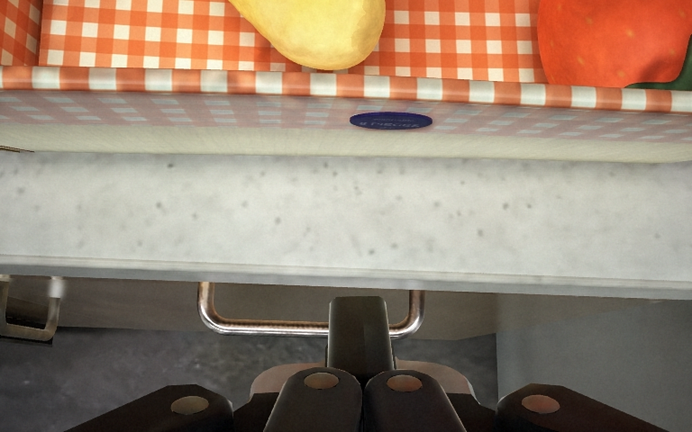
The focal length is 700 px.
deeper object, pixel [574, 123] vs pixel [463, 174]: pixel [463, 174]
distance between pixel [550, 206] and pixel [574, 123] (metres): 0.085
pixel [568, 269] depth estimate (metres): 0.237
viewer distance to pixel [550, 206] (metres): 0.241
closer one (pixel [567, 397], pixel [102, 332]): pixel [567, 397]
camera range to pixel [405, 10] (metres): 0.245
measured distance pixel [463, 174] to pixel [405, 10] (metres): 0.061
